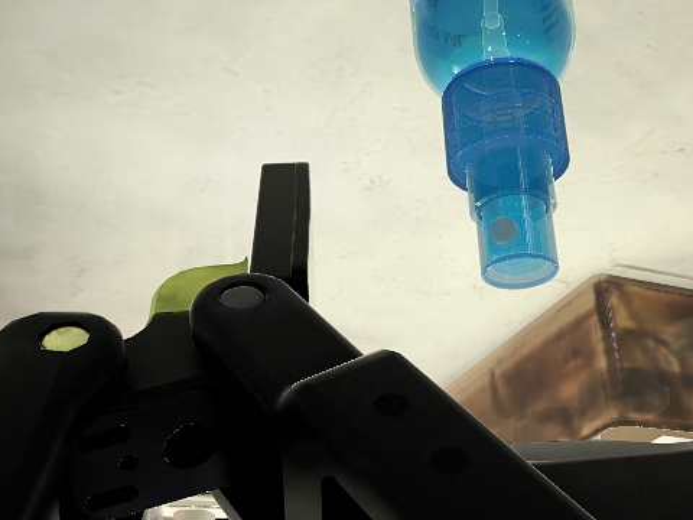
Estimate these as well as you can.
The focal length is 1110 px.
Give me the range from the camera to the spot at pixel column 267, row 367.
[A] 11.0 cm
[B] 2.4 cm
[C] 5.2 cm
[A] 11.0 cm
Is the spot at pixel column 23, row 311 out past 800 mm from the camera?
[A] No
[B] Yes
[A] No
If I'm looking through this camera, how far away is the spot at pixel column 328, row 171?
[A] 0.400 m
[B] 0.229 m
[A] 0.400 m
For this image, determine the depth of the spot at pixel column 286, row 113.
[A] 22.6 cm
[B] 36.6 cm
[B] 36.6 cm
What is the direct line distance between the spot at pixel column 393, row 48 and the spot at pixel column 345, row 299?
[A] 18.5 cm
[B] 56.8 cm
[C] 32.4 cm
[A] 18.5 cm
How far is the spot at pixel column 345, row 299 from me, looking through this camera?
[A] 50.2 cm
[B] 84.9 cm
[A] 50.2 cm
